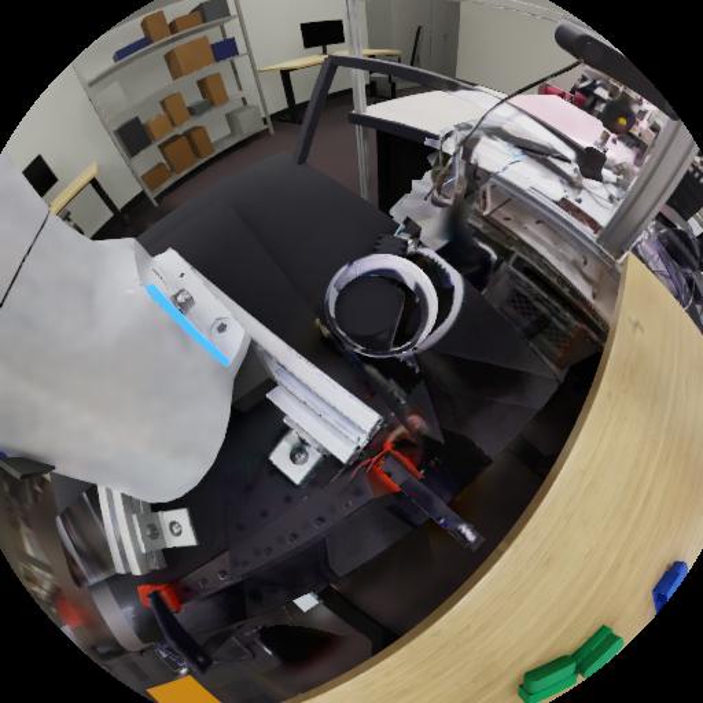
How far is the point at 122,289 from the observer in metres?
0.090

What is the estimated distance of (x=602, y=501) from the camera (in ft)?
0.589

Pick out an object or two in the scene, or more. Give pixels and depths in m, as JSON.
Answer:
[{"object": "ring", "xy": [367, 287], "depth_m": 0.236}]

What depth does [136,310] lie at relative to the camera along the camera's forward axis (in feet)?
0.307

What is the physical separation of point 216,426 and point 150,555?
0.171 metres

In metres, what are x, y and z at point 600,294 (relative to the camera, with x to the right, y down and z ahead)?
(0.722, -0.165, 0.564)

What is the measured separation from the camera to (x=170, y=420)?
11.7cm

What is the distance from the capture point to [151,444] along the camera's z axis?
0.106 metres

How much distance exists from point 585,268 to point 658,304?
415mm

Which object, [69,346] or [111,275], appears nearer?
[69,346]

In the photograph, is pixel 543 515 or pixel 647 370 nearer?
pixel 543 515

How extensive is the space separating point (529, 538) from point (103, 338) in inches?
13.28

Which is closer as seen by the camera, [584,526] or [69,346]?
[69,346]

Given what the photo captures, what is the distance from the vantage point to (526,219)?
2.269 ft

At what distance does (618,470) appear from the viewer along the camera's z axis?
18.9 centimetres

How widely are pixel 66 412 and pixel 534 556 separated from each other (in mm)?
348

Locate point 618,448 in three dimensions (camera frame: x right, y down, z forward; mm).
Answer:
(306, 111, 199)

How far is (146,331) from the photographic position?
9.9 cm
